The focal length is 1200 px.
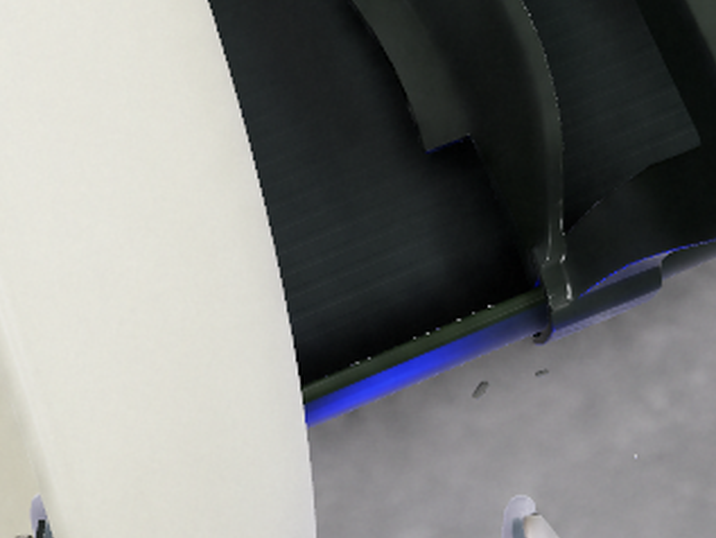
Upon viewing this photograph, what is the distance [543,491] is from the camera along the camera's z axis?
0.791 ft

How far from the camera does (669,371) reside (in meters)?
0.245

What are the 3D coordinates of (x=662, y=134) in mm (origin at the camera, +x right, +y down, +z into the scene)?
(59, -26, 242)

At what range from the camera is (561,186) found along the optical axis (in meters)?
0.220

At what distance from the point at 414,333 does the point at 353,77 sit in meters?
0.052

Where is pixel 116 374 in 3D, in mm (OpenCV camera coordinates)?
(-13, 6, 63)

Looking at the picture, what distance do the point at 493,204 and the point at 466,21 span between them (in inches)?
1.41

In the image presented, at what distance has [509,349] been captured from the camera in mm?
244

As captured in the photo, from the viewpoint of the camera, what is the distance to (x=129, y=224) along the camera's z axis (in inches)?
2.52

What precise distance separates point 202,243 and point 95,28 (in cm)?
1.4

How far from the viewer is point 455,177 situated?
0.239 metres

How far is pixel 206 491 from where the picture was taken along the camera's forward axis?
70 millimetres

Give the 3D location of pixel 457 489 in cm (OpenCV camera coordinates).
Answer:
(1.9, 4.3, 24.0)

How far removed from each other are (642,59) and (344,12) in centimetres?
5.9

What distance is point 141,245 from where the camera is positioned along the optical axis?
0.212ft

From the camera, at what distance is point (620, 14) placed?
0.798 ft
